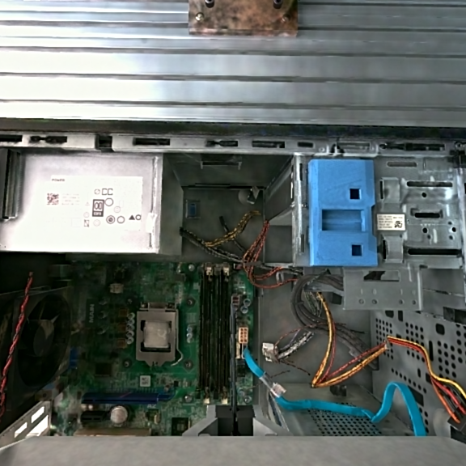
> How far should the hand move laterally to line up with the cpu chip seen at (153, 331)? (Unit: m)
0.089 meters left.
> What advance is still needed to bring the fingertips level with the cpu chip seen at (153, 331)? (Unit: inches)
6.9 inches.
